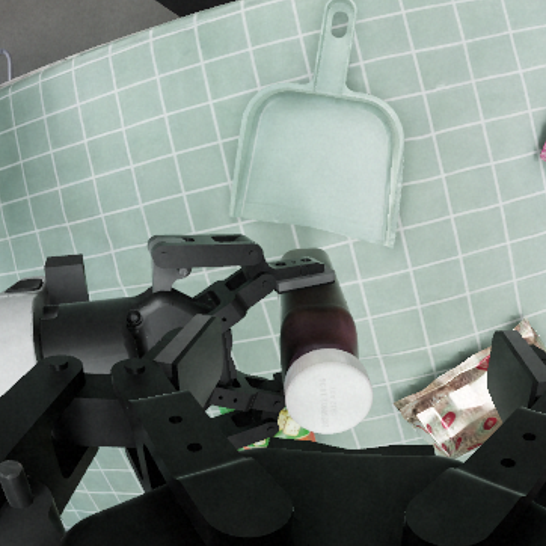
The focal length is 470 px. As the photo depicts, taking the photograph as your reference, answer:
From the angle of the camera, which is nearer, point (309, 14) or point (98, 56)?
point (309, 14)

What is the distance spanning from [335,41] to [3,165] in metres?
0.394

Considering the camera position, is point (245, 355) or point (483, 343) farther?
point (245, 355)

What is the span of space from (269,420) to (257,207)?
0.672 ft

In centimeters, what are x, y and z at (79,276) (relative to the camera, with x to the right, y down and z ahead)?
(-12.2, 0.7, 28.3)

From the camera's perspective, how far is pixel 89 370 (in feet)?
0.701

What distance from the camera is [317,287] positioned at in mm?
272

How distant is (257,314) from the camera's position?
45.8cm

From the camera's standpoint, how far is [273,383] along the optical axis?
29.6 centimetres

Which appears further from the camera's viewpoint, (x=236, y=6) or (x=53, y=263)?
(x=236, y=6)

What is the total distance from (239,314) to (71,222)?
304mm

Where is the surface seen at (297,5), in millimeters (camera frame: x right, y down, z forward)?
(15, -237, 371)

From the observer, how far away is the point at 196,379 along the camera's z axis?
5.10 inches

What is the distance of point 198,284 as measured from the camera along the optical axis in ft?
1.516

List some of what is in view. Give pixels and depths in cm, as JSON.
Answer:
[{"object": "dark brown bottle", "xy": [328, 309], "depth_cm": 24.0}, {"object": "light green dustpan", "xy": [302, 180], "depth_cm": 41.1}]

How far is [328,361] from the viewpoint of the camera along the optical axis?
0.695 ft

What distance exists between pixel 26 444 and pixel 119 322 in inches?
6.03

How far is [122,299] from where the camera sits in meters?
0.248
